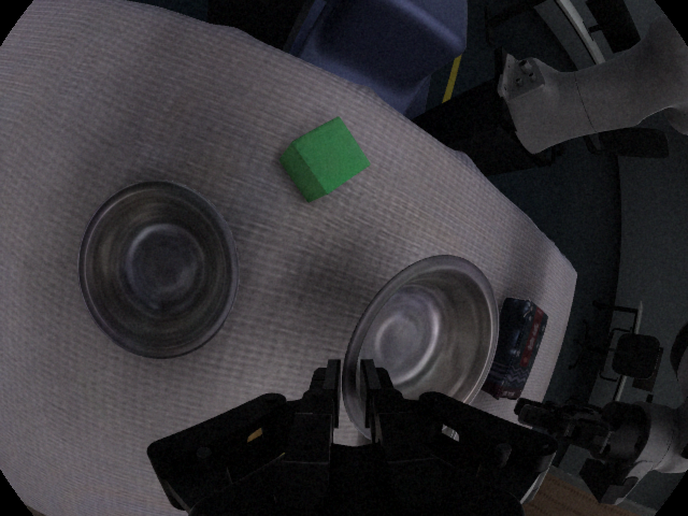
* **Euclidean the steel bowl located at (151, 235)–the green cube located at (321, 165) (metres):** 0.159
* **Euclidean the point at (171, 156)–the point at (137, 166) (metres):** 0.034
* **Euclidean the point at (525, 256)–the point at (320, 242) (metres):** 0.384
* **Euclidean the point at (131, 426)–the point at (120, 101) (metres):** 0.320
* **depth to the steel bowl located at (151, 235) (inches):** 7.9
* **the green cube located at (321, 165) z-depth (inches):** 8.3
